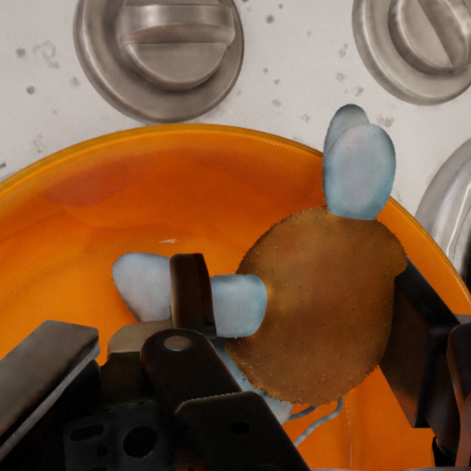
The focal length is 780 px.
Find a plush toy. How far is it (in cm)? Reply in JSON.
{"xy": [297, 337], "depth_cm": 15.1}
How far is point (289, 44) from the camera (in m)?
0.25
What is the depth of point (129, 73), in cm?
22.4
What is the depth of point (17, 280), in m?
0.19
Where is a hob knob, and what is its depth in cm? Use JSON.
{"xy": [445, 22], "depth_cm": 25.1}
